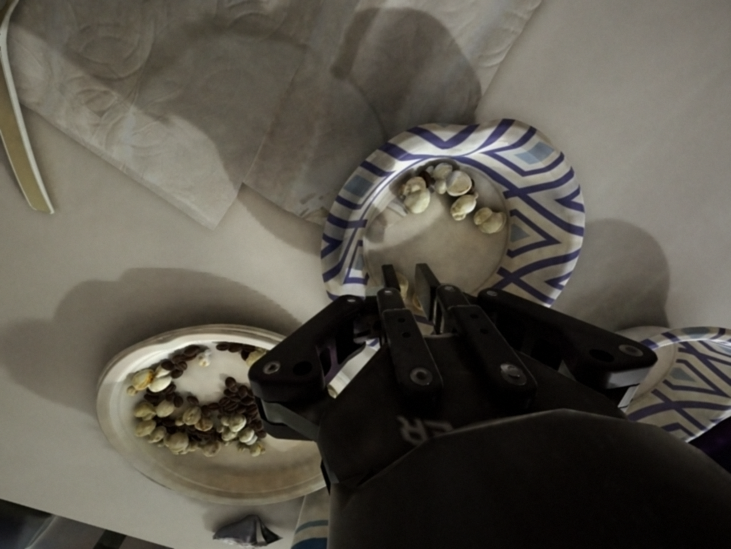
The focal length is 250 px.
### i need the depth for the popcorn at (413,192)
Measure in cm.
15.0cm

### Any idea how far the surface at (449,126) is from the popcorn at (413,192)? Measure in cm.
4.0cm

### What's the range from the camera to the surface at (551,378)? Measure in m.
0.077m

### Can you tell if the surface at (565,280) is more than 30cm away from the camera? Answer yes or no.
no

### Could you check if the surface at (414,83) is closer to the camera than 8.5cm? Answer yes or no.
no

